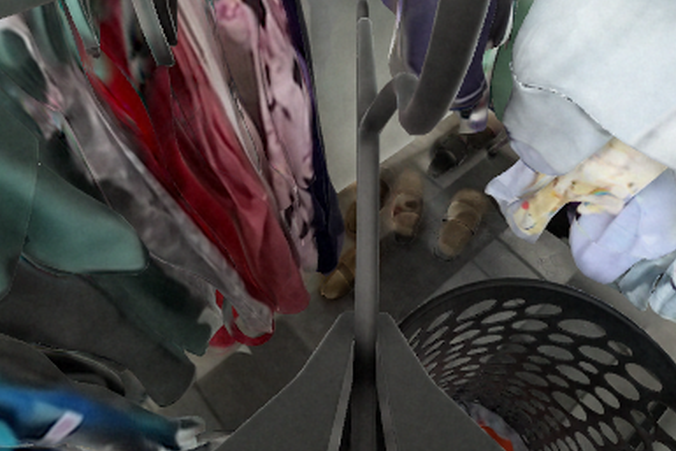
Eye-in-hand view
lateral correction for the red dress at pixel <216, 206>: left
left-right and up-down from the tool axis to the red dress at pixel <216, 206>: left 15 cm, down 14 cm
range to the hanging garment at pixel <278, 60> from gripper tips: 40 cm
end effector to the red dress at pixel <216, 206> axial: 34 cm
